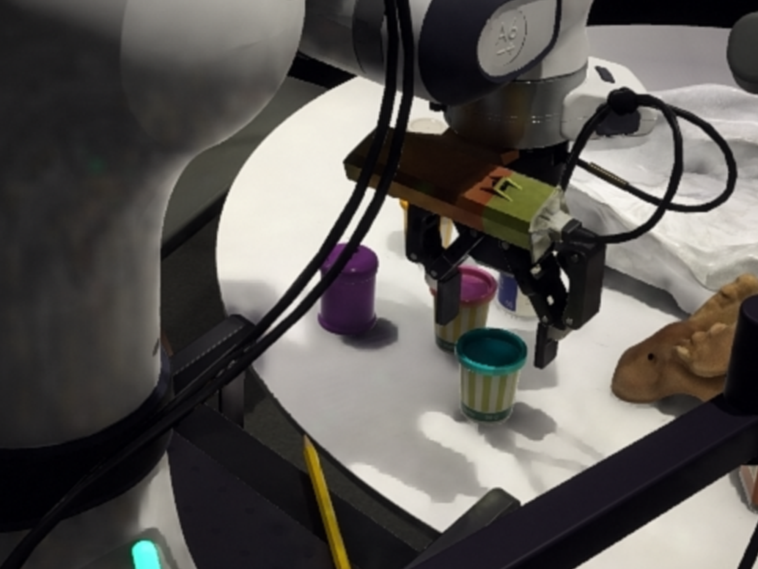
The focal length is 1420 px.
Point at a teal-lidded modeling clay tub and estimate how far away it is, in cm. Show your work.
Location: (499, 395)
Endpoints: (460, 393), (514, 398)
Apparent size = √((514 - 460)² + (398 - 393)²) = 54 px
Actual size ≈ 3.8 cm
Distance = focal length × actual size / apparent size = 1420 × 3.8 / 54 = 99.9 cm
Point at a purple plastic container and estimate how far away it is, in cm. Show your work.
Location: (357, 304)
Endpoints: (321, 306), (374, 304)
Apparent size = √((374 - 321)² + (306 - 304)²) = 53 px
Actual size ≈ 4.1 cm
Distance = focal length × actual size / apparent size = 1420 × 4.1 / 53 = 109.8 cm
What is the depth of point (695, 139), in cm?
131.1
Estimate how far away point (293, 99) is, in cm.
222.6
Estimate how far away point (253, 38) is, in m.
0.470
